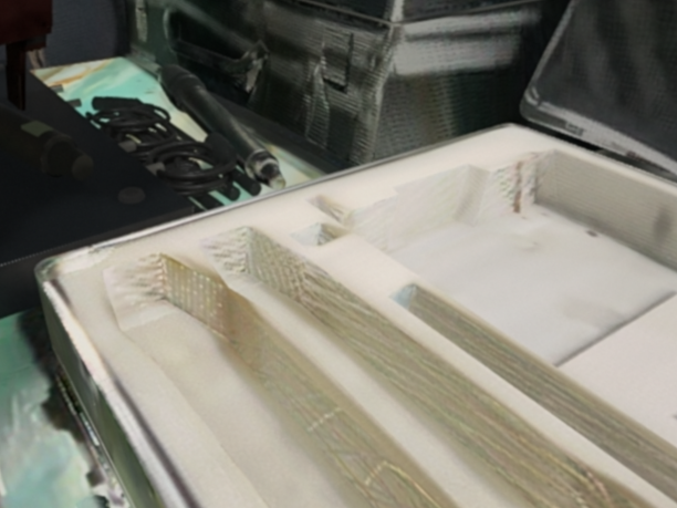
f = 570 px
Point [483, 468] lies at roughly 302 mm from the camera.
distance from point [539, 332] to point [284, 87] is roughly 385 mm
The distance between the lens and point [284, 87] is 650 mm.
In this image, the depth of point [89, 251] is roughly 344 mm.
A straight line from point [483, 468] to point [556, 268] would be 234 mm long.
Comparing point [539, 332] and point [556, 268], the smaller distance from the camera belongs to point [539, 332].
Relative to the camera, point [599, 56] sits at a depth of 547 mm.
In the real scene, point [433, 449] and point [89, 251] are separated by 235 mm, point to point.
